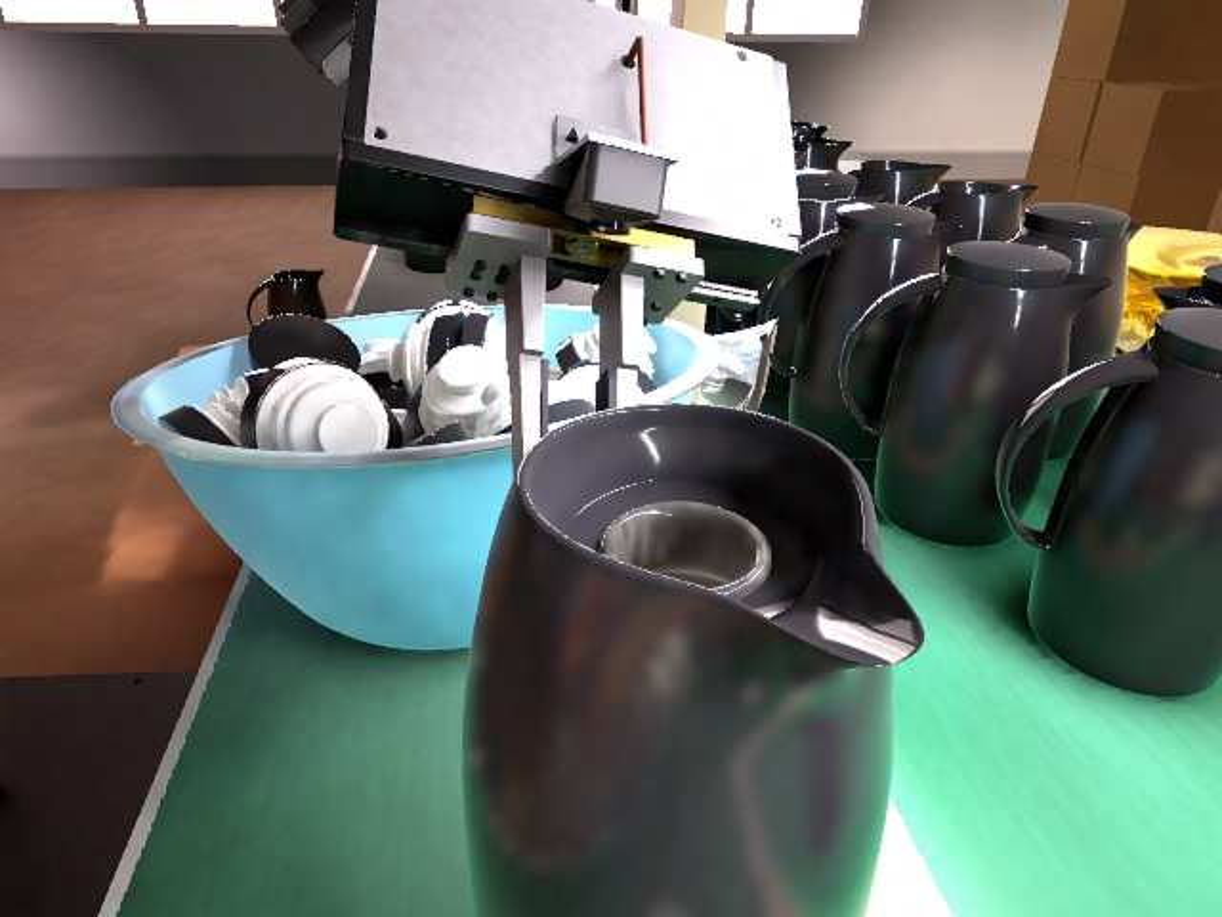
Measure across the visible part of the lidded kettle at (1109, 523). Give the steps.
Physical size: about 19.3 cm
Endpoints: (1109, 357), (1109, 685)
Size in pixels = 685 - 357 = 328 px
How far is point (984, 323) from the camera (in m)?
0.541
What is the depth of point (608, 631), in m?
0.157
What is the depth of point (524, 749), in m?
0.175
